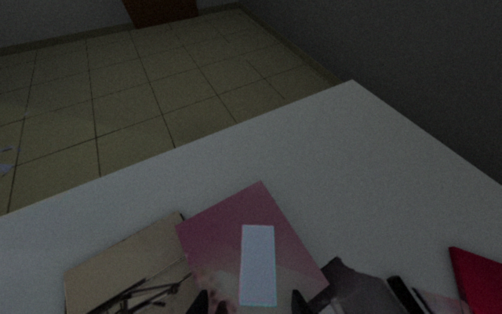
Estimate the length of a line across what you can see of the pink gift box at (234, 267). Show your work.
True size ≈ 8.0 cm
Edge pixels: (197, 288), (297, 235)
Size in the image = √((297 - 197)² + (288 - 235)²) = 113 px
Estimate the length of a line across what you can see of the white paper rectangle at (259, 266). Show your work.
True size ≈ 2.5 cm
Edge pixels: (240, 266), (275, 266)
Size in the image = 275 - 240 = 35 px
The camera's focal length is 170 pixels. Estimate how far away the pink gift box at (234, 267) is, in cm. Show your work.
Depth = focal length · true size / size in the image = 170 · 8.0 / 113 = 12.0 cm
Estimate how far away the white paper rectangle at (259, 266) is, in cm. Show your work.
Depth = focal length · true size / size in the image = 170 · 2.5 / 35 = 12.1 cm
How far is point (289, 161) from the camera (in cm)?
22.8
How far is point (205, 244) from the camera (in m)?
0.13
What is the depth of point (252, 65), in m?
1.69
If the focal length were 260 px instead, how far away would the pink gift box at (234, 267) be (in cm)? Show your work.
Depth = focal length · true size / size in the image = 260 · 8.0 / 113 = 18.4 cm
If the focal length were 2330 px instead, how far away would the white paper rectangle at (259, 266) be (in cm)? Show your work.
Depth = focal length · true size / size in the image = 2330 · 2.5 / 35 = 166.4 cm
